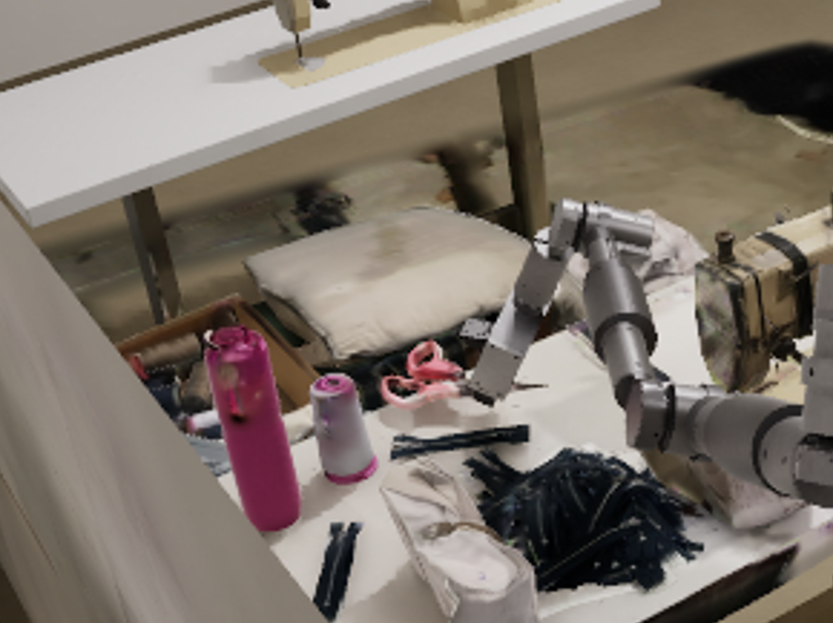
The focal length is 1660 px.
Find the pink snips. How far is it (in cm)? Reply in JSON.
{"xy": [426, 394], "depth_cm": 194.0}
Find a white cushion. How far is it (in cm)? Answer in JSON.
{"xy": [323, 288], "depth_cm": 254.1}
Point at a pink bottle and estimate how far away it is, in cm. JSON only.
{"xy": [251, 374], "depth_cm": 169.8}
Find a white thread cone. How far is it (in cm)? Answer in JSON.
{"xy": [337, 440], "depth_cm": 183.1}
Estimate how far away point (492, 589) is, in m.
1.558
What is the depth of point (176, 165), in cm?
267.5
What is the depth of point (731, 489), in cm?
170.0
